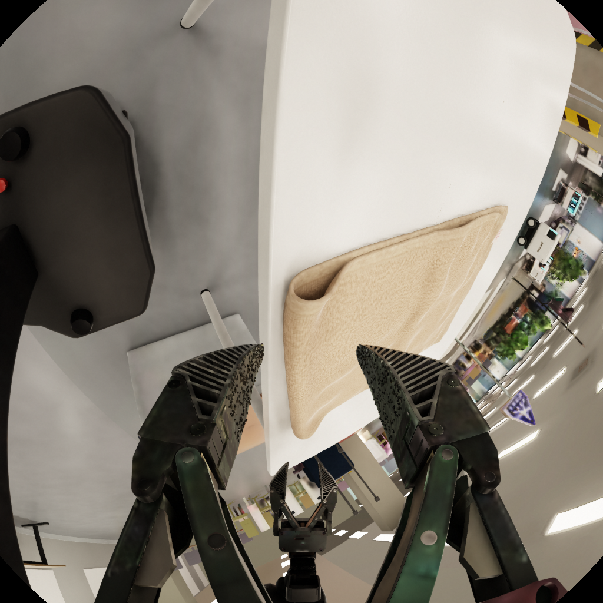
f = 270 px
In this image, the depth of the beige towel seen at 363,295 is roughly 245 millimetres.
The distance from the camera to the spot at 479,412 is 71 millimetres.
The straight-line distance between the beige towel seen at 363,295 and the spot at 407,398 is 169 millimetres.
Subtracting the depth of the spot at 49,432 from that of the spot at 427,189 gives -832 millimetres.
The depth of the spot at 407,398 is 82 millimetres.
